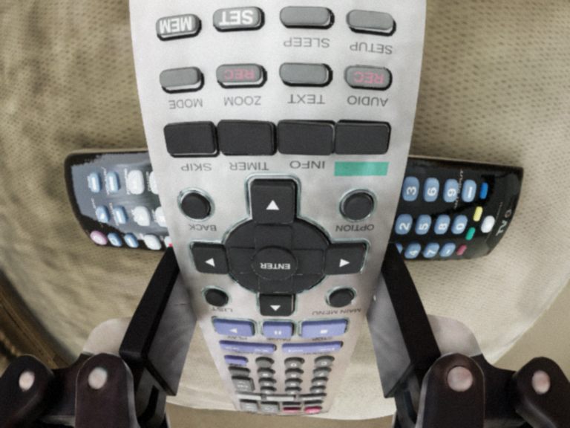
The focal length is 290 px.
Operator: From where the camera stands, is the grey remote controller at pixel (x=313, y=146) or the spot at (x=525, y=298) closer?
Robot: the grey remote controller at pixel (x=313, y=146)
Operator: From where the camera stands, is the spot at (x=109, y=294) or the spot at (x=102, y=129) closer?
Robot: the spot at (x=102, y=129)
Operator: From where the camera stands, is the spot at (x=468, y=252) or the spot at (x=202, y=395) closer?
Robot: the spot at (x=468, y=252)
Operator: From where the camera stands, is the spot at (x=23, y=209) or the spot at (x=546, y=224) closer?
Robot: the spot at (x=546, y=224)
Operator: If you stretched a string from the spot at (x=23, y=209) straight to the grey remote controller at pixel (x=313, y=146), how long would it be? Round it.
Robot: 20 centimetres
